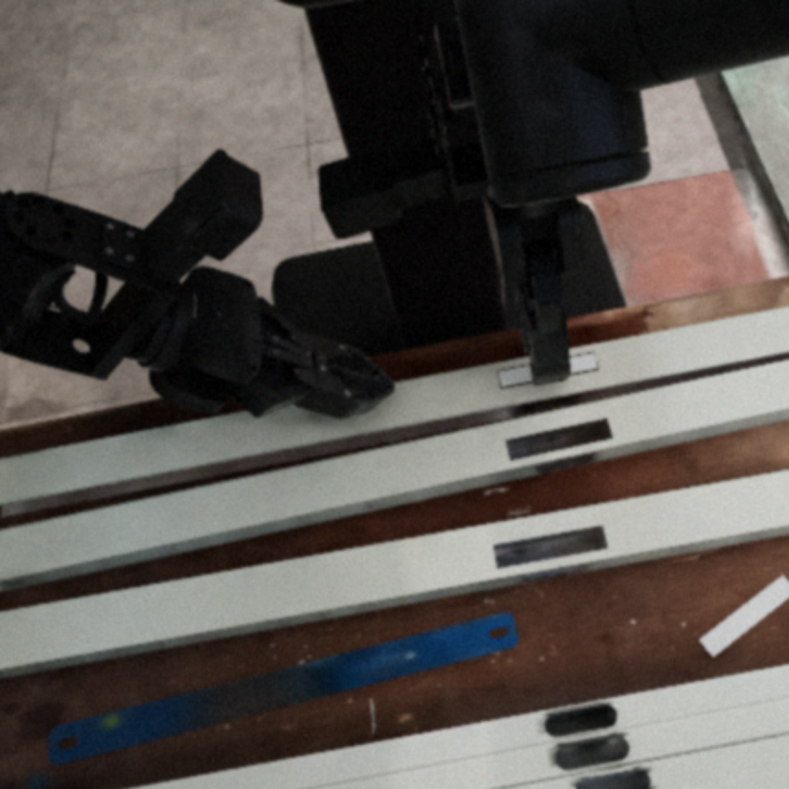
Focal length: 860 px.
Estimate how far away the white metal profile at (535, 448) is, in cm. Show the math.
Actual size ≈ 4.4 cm
Edges: (528, 414), (541, 472)
Size in the image = √((541 − 528)² + (472 − 414)²) = 59 px
Distance from the camera = focal length × actual size ÷ size in the image = 860 × 4.4 ÷ 59 = 64.1 cm
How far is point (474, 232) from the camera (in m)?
1.034
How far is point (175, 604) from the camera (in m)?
0.586
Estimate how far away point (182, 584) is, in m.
0.593
